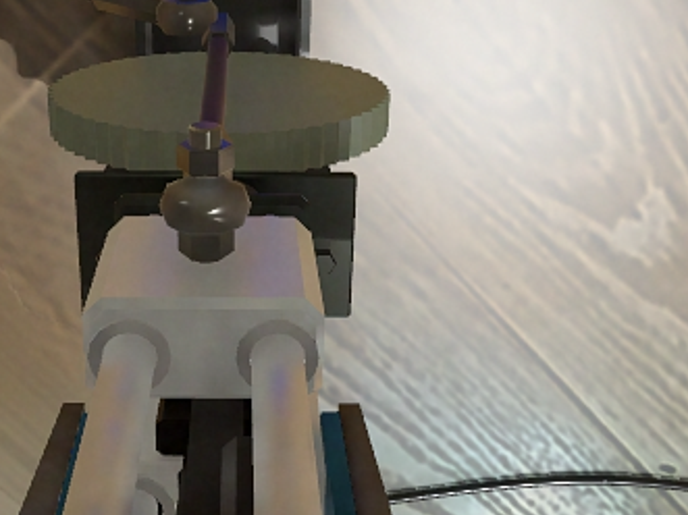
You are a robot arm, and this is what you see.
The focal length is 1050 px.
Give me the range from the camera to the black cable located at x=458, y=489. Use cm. That's 42.5 centimeters.
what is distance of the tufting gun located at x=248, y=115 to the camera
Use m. 0.242 meters, roughly.
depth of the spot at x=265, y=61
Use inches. Maybe 11.6 inches.
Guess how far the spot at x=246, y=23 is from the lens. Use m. Roughly 0.345 meters.
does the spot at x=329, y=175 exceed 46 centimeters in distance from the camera No
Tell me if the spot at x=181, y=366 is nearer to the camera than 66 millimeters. No
